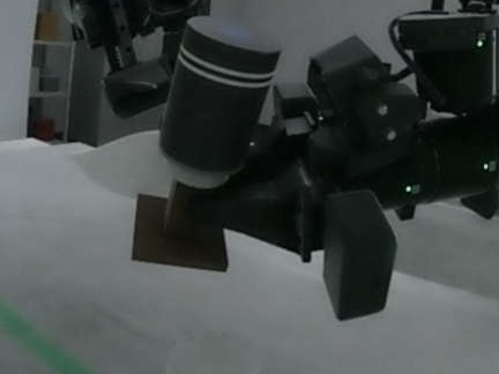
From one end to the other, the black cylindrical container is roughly 3.3 in.
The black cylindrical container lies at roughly 9.3 in from the camera.
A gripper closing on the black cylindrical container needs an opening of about 2.0 in.
